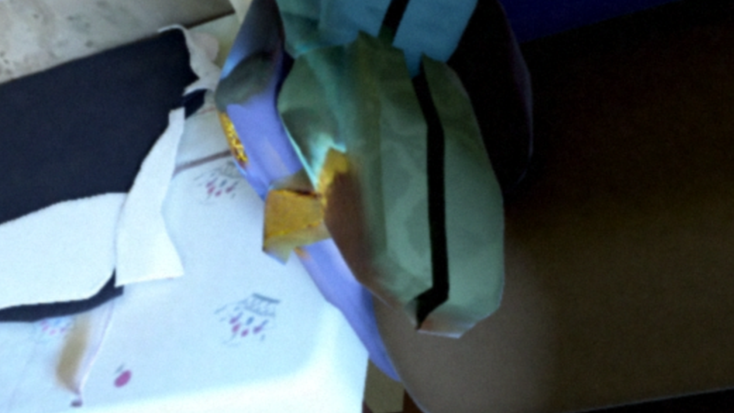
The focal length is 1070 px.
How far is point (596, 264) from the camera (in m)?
0.660
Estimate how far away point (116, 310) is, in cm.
91.9
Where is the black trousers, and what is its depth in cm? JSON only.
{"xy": [61, 174], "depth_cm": 110.1}
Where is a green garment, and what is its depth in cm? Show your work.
Pixel: (434, 213)
Endpoints: (348, 42), (466, 330)
Size in pixels = √((466 - 348)² + (330 - 42)²) = 311 px
Physical size ≈ 18.4 cm
Distance from the camera = focal length × physical size / size in pixels = 1070 × 18.4 / 311 = 63.3 cm
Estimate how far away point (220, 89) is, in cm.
68.0
